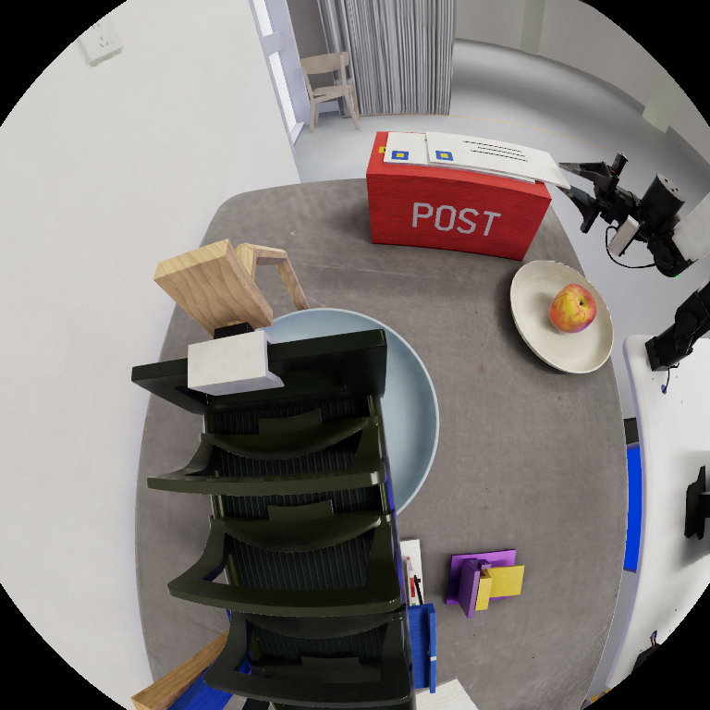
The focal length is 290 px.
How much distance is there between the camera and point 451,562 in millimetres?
268

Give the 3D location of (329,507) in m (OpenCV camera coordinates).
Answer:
(-0.014, 0.084, 0.144)

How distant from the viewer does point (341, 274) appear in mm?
447

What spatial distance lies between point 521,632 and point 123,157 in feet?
2.968

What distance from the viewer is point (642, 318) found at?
1108 mm

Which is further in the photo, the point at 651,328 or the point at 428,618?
the point at 651,328

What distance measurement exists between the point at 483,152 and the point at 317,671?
602 mm

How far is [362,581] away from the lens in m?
0.135

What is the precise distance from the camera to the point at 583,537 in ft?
0.828

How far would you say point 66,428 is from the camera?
23.5cm

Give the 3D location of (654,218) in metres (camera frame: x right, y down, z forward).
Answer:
(0.452, -0.205, 0.232)

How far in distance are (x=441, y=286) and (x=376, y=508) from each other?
0.354m

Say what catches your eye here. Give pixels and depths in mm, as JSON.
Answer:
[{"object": "white envelope", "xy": [513, 158], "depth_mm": 325}, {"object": "black plate rack", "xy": [307, 490], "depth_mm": 91}, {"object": "post box", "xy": [514, 215], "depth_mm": 345}, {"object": "red apple", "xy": [579, 311], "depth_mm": 310}, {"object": "purple yellow holder", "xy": [472, 585], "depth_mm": 215}, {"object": "light-brown wooden hook", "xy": [214, 280], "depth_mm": 89}]

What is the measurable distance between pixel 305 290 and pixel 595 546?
23.20 inches

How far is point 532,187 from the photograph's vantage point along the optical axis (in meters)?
0.306

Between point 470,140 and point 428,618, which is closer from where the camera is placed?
point 428,618

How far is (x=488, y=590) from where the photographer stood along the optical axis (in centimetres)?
21.0

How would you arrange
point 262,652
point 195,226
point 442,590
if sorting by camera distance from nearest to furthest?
point 262,652
point 442,590
point 195,226
